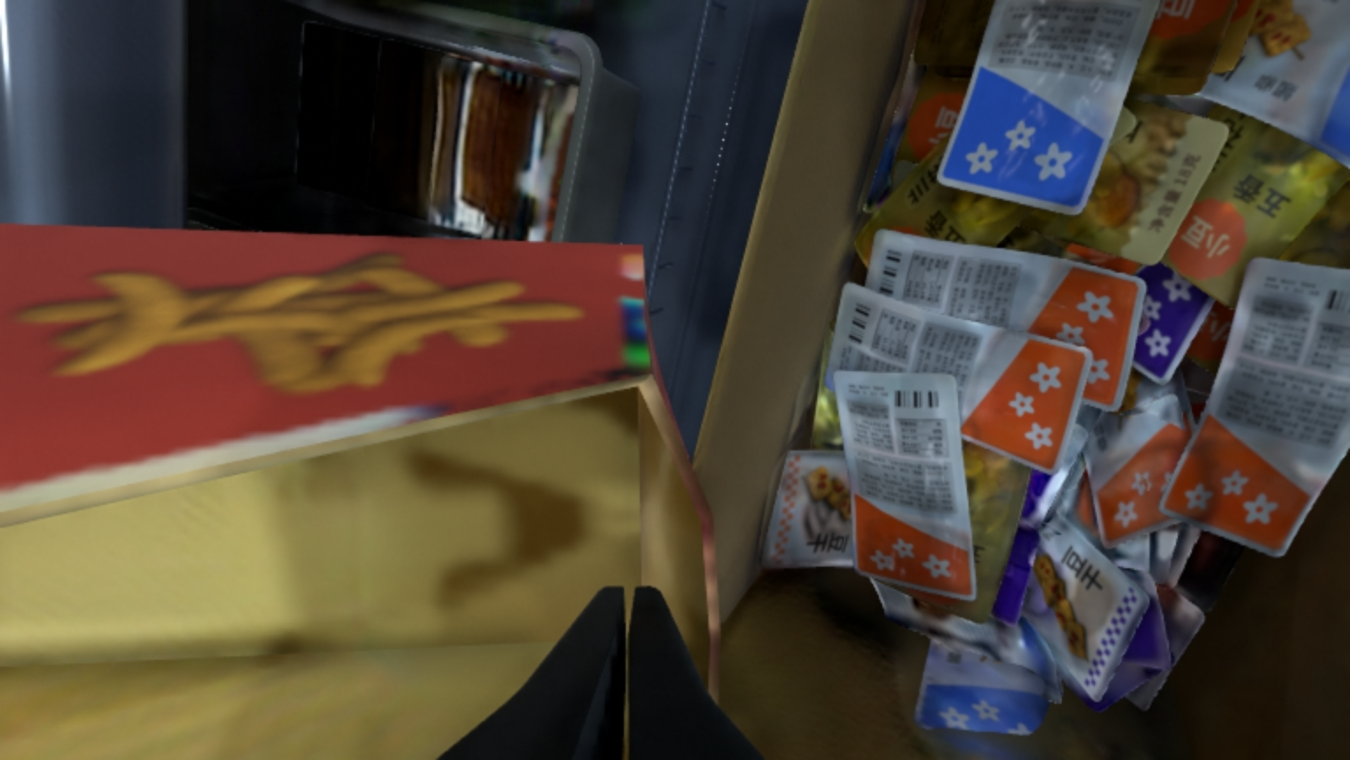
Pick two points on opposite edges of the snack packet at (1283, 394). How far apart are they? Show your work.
Physical span ≈ 12.1 cm
Edge pixels: (1230, 539), (1330, 267)
Span in the image = sqrt((1330 - 1230)^2 + (539 - 267)^2) = 290 px
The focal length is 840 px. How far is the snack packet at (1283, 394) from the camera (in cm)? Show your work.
Distance from the camera = focal length * physical span / span in the image = 840 * 12.1 / 290 = 35.0 cm
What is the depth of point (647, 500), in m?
0.140
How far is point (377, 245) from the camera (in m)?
0.120
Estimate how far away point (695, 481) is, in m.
0.095
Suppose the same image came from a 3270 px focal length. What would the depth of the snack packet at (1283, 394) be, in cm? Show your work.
Distance from the camera = focal length * physical span / span in the image = 3270 * 12.1 / 290 = 136.4 cm
